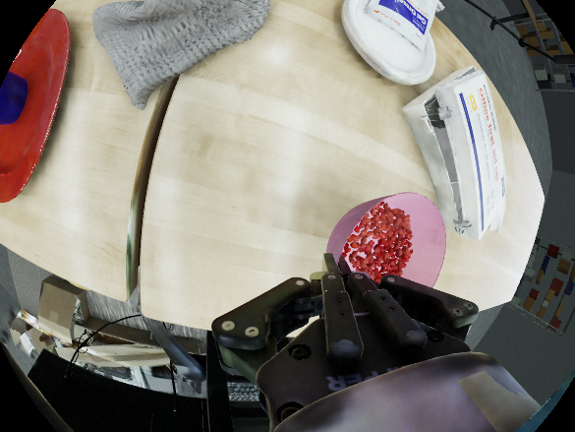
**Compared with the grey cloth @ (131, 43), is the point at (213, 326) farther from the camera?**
no

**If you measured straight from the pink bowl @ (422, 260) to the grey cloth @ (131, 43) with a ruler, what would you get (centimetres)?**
The pink bowl @ (422, 260) and the grey cloth @ (131, 43) sit about 36.2 centimetres from each other.

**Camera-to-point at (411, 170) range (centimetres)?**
From the viewpoint of this photo, the point at (411, 170) is 27.2 centimetres away.

